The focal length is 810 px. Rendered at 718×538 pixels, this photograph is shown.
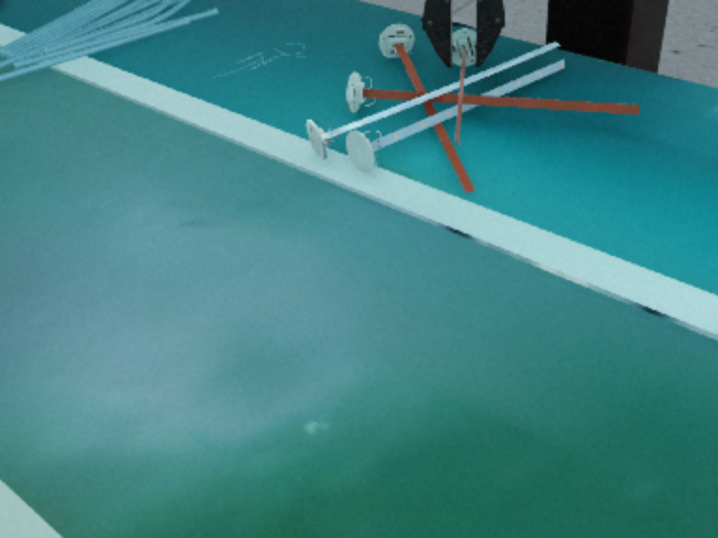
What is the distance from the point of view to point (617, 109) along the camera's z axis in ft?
2.515

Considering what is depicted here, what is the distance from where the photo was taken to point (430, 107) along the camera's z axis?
83.2cm

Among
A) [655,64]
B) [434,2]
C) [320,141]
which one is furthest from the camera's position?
[655,64]

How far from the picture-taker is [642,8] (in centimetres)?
131.3

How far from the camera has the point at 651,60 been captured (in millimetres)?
1439

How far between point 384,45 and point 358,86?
0.389 ft

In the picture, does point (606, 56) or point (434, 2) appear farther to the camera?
point (606, 56)

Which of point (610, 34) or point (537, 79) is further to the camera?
point (610, 34)

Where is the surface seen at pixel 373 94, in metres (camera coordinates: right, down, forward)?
(0.015, -0.183, 0.845)

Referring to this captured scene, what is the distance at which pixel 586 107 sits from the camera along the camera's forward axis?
2.546ft

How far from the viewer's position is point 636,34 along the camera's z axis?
1.335 m

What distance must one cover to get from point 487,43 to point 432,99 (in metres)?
0.084

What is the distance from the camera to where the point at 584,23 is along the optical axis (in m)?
1.339

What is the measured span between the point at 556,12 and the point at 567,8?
0.074 ft

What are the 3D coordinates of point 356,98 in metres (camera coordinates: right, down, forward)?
(-0.003, -0.180, 0.848)

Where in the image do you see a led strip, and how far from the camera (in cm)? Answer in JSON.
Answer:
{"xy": [363, 152], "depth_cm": 75.5}

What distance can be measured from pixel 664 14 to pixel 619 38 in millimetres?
158

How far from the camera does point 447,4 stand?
0.824 meters
